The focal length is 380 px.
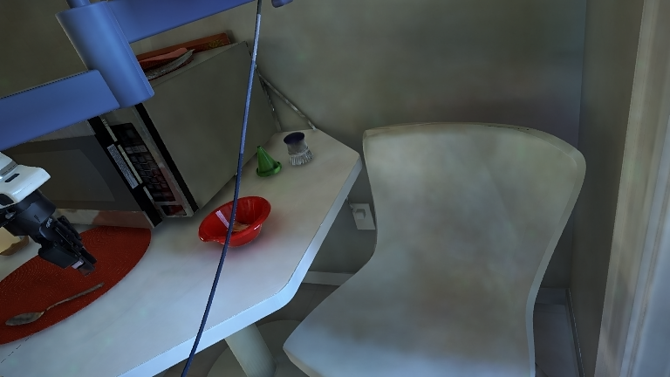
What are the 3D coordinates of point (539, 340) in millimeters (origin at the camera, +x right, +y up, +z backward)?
(636, -473, -1173)

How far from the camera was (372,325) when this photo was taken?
2.803ft

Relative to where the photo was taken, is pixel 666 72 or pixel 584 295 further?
pixel 584 295

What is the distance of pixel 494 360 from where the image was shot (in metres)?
0.71

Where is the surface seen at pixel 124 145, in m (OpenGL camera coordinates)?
(-0.441, 0.090, -0.790)

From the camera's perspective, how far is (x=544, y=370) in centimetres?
109.5

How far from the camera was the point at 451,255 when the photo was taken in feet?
3.00

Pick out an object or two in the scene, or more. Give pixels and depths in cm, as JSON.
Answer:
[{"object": "metal spoon", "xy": [15, 322], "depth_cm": 69.6}, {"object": "green cone funnel", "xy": [263, 159], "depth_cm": 98.7}, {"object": "scrub brush", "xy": [303, 154], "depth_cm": 100.2}]

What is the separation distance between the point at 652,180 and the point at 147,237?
90.9 cm

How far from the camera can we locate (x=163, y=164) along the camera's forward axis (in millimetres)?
786

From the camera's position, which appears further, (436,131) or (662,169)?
(436,131)

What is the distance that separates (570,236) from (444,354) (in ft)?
2.06

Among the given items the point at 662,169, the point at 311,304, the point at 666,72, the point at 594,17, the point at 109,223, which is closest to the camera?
the point at 666,72

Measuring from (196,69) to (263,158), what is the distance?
0.867 ft

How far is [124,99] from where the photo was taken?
203mm

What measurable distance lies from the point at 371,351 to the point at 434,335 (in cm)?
14.0

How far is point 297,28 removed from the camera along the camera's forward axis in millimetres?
1046

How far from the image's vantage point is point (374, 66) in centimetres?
103.2
